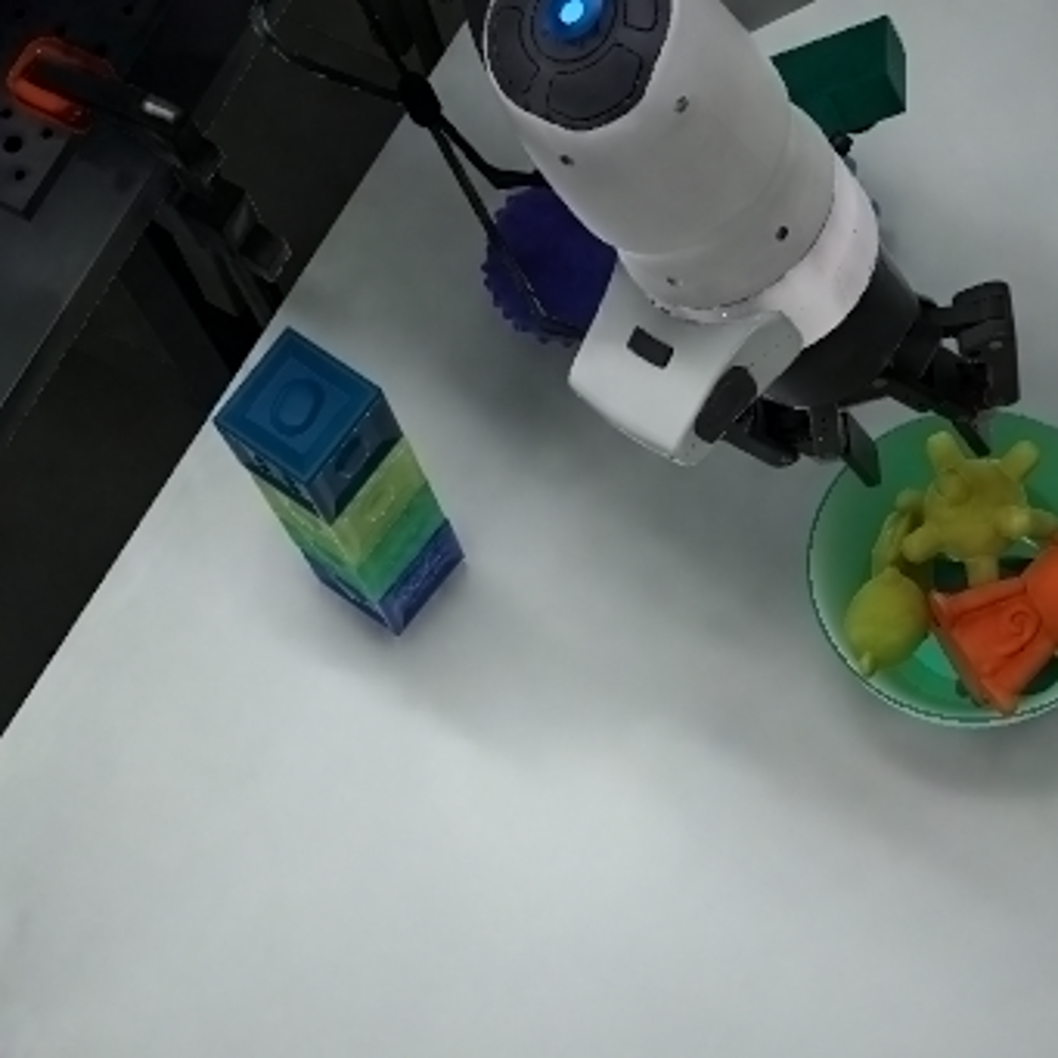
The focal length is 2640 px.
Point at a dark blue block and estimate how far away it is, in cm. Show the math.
Pixel: (342, 432)
Endpoints: (246, 375), (371, 475)
Span in the image = √((371 − 246)² + (475 − 375)²) = 160 px
Real span ≈ 7.3 cm
Distance from the camera = focal length × real span ÷ span in the image = 2640 × 7.3 ÷ 160 = 120.5 cm
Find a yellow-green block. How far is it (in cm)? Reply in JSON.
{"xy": [355, 544], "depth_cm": 120.0}
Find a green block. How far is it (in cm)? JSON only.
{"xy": [376, 566], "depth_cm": 124.7}
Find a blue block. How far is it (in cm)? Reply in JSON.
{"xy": [426, 578], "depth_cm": 130.7}
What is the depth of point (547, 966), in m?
1.257
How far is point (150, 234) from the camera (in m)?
1.648
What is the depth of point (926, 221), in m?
1.336
